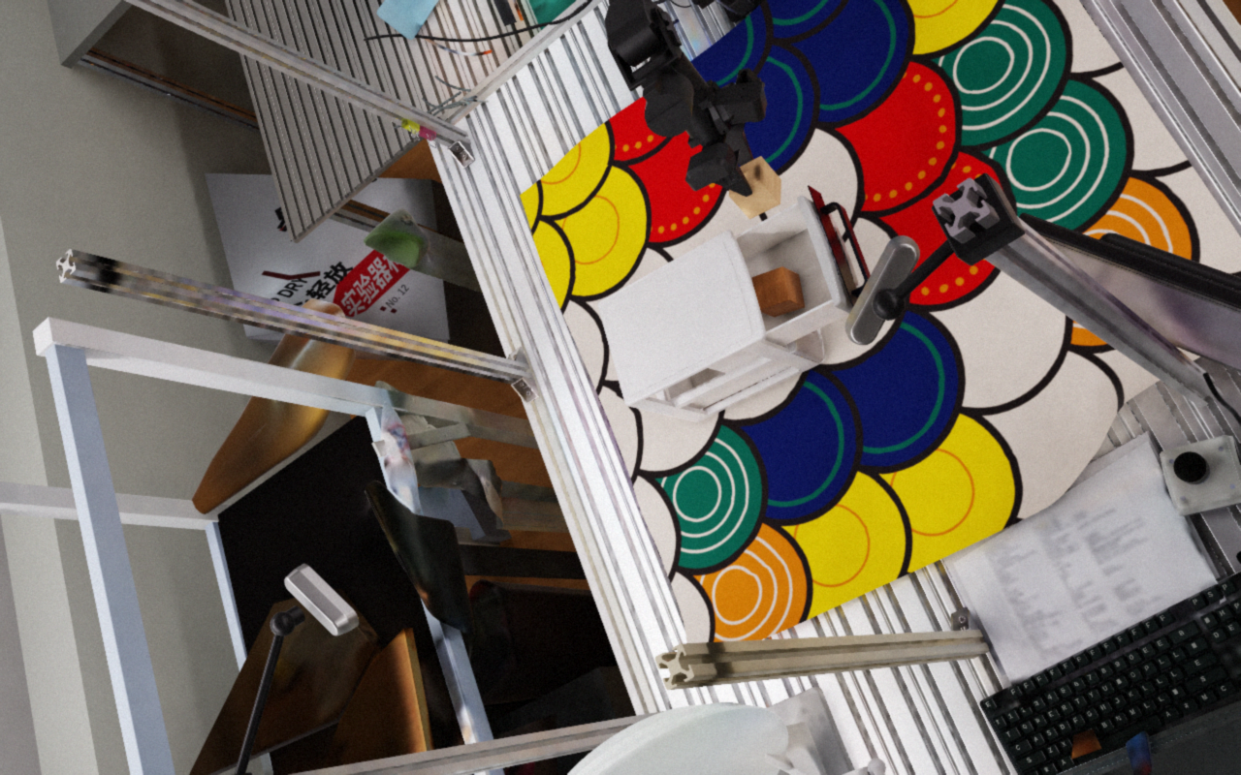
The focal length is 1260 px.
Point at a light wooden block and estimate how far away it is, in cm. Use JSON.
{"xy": [764, 179], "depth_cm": 165.0}
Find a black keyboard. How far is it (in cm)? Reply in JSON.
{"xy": [1152, 656], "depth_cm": 151.9}
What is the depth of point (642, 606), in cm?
196.0
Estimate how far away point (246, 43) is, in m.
1.902
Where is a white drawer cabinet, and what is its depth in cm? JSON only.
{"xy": [668, 328], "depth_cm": 176.6}
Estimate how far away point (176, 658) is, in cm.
260.6
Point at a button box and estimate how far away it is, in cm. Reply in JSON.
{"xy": [1195, 485], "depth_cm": 148.7}
